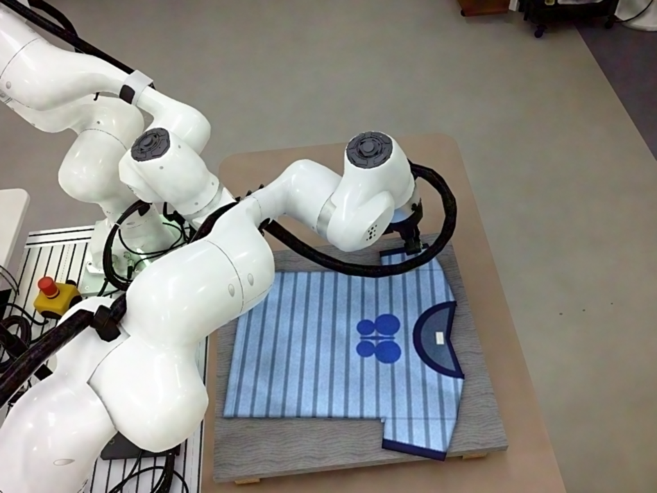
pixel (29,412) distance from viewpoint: 0.67 metres
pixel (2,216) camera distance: 1.62 metres
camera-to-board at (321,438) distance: 1.00 metres
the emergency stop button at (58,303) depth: 1.44 metres
